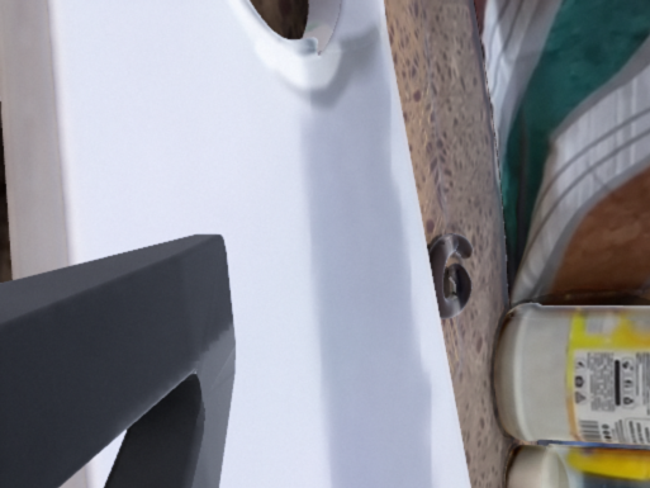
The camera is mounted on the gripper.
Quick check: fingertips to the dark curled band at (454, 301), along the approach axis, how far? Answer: approx. 339mm
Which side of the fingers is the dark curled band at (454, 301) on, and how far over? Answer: right: 20mm
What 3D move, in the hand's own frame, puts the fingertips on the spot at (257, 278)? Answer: left: 42mm, then down: 72mm, then forward: 132mm
